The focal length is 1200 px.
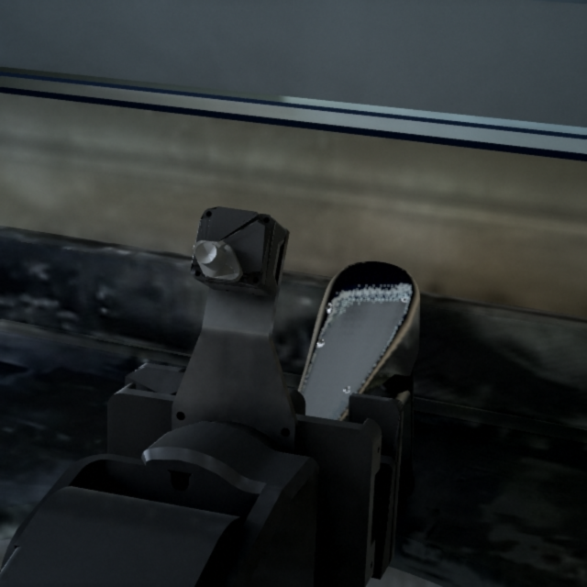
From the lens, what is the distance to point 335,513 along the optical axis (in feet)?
1.40

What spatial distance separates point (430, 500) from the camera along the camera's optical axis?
2.089 feet

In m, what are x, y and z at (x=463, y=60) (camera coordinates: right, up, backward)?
(0.079, 0.107, -0.554)

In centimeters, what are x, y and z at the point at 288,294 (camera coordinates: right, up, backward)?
(-0.3, -0.1, -71.2)

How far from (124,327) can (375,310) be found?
0.808 feet

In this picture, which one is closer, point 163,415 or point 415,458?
point 163,415

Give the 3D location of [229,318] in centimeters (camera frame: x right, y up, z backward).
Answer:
(-2.2, -0.9, -42.1)

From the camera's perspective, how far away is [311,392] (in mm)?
540

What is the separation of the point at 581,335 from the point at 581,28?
188 millimetres

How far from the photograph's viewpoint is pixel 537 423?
687mm

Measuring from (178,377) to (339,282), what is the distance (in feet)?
0.51

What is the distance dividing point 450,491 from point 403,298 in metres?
0.12

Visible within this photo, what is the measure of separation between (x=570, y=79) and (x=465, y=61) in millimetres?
49

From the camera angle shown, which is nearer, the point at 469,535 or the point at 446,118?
the point at 446,118

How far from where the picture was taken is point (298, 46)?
0.58 m

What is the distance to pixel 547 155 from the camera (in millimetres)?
559

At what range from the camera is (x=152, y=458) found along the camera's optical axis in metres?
0.39

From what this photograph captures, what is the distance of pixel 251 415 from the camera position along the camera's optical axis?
0.42m

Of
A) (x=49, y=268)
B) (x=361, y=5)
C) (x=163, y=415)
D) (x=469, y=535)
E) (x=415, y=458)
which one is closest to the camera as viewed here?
(x=163, y=415)

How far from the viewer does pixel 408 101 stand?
1.883ft

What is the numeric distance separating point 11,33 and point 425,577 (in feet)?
1.18

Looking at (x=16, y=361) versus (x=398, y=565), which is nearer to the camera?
(x=398, y=565)

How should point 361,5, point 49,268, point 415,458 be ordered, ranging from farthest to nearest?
point 49,268
point 415,458
point 361,5
